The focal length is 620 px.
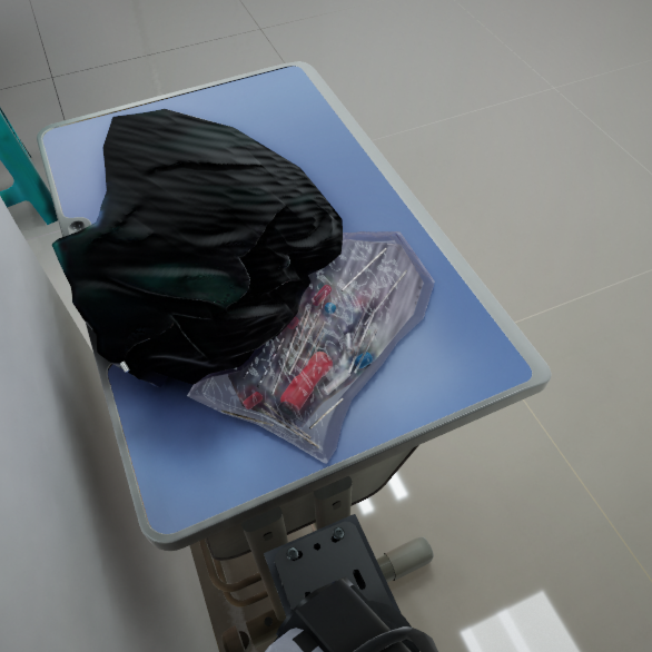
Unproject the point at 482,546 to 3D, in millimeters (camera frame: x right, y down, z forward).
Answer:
(315, 445, 1248)

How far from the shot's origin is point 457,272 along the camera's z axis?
2.179 ft

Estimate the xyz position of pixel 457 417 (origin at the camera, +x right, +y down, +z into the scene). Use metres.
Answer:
(0.119, 0.083, 0.560)

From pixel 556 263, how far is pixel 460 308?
1.175 metres

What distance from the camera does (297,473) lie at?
53.3 cm

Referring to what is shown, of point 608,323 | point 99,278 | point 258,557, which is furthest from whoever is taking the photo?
point 608,323

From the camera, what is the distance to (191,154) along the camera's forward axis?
0.706 m

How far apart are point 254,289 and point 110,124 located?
404mm

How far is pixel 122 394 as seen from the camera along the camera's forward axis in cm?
58.2

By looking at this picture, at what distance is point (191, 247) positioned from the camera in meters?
0.558

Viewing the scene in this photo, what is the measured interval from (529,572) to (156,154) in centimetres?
103.6

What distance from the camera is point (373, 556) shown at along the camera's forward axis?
489 millimetres

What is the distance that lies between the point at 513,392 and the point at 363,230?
0.822ft

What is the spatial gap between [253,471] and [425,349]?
0.203m

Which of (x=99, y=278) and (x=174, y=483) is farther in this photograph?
(x=99, y=278)

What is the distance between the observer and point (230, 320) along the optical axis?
514 millimetres

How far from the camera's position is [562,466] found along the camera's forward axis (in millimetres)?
1345

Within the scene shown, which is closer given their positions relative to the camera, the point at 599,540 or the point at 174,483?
the point at 174,483

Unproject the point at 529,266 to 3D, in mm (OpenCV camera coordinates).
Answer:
(555, -163, 1684)

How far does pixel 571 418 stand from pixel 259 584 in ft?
2.545

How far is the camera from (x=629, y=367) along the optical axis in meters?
1.490

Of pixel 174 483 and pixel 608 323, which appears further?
pixel 608 323

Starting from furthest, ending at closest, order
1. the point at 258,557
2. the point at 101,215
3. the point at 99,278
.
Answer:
the point at 258,557 > the point at 101,215 > the point at 99,278
